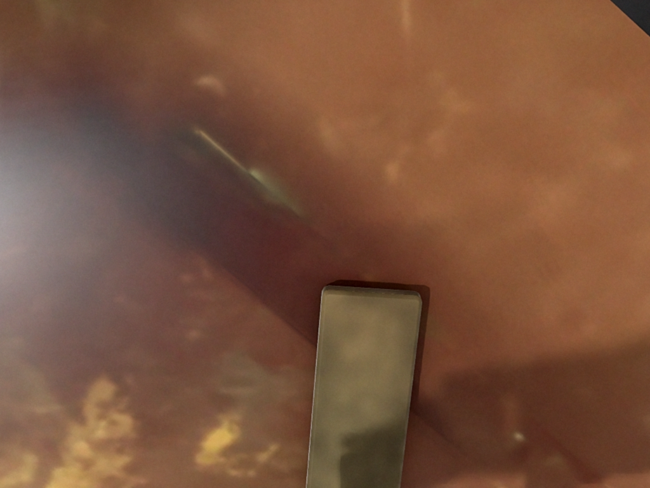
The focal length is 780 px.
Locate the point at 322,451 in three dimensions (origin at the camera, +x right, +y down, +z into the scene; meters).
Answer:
(-0.001, 0.050, 0.187)

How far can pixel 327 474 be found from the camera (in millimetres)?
189

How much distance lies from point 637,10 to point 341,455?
27.3cm

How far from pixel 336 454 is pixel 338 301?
0.127 ft

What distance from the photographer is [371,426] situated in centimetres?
18.6

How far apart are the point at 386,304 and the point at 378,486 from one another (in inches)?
1.85

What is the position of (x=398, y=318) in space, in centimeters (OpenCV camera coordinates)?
(1.7, 1.7, 17.8)

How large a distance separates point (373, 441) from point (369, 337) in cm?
2.7

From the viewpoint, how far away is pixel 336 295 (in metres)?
0.176

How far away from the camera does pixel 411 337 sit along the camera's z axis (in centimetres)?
17.9

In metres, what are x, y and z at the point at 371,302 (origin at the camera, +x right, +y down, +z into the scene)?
(0.011, 0.013, 0.177)

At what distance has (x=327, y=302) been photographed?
177 millimetres

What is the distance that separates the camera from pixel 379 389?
0.600ft

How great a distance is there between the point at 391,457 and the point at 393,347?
2.9cm

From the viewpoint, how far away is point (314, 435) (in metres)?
0.186

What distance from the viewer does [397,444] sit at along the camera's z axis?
0.614ft

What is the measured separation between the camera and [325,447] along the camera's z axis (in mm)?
187

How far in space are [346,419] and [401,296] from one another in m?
0.033
